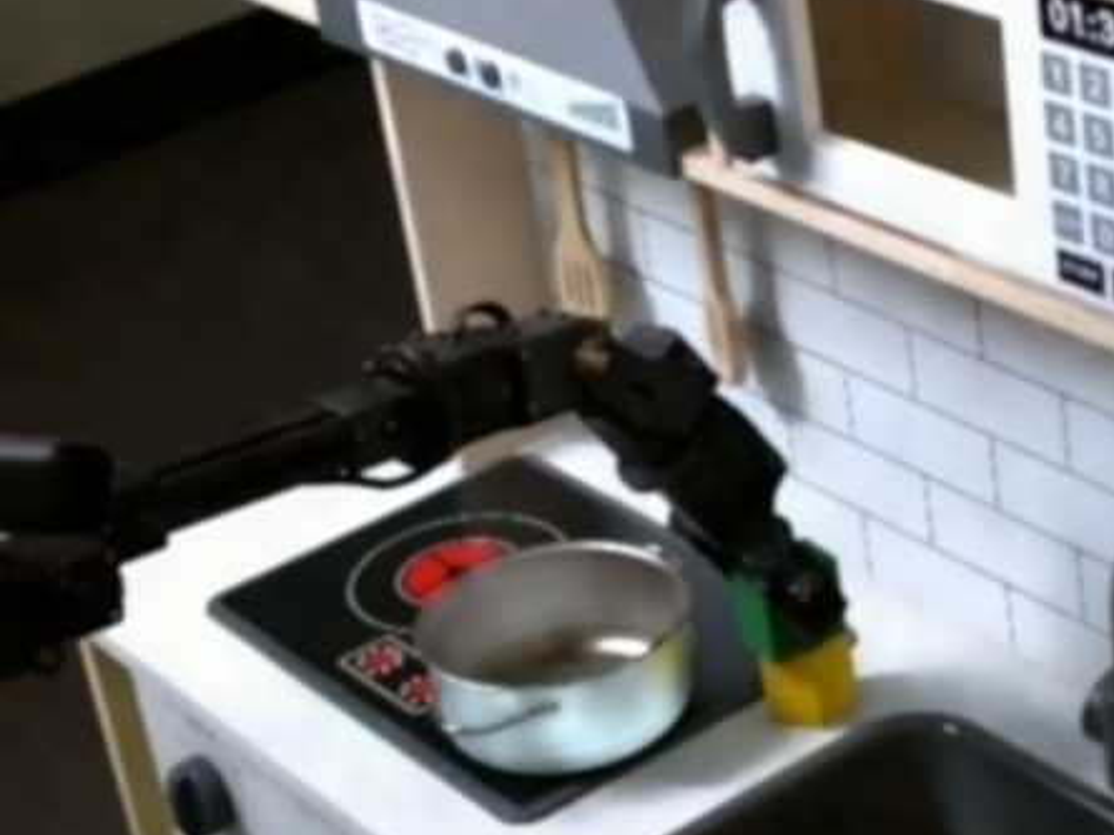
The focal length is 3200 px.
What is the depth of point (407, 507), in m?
1.593
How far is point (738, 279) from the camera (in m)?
1.476
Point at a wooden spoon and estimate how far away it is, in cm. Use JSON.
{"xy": [733, 354], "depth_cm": 145.5}
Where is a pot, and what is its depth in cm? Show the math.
Location: (558, 665)
Edges: (421, 656), (689, 656)
Apparent span = 689 - 421 = 268 px
Real span: about 11.5 cm
Distance from the camera = focal length * real span / apparent span = 3200 * 11.5 / 268 = 137.3 cm
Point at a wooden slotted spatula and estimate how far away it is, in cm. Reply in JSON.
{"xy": [575, 277], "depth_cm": 155.1}
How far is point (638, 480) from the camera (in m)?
1.290
